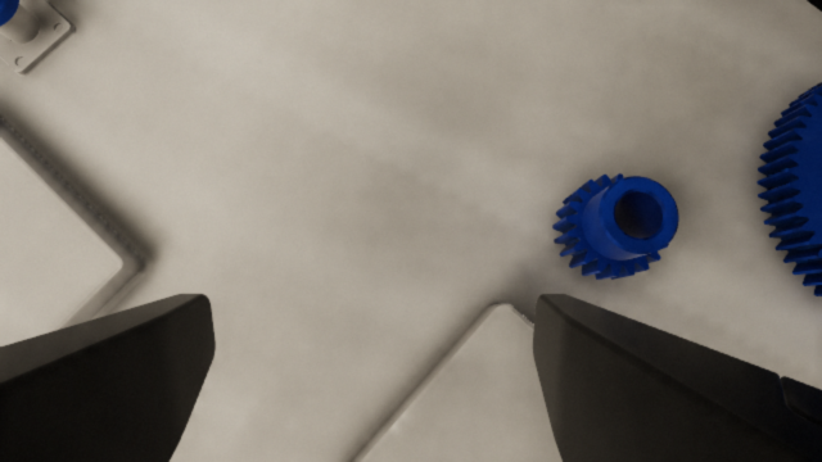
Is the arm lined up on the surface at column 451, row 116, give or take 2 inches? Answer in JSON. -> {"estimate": true}
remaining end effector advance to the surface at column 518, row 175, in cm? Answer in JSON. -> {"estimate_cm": 4.8}
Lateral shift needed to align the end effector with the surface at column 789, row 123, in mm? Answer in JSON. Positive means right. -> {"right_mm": 92}
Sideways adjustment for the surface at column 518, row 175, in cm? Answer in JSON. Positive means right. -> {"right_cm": 3.2}
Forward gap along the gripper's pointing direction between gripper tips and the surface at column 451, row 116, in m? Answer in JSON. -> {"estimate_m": 0.054}
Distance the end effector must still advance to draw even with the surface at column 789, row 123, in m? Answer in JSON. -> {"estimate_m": 0.046}
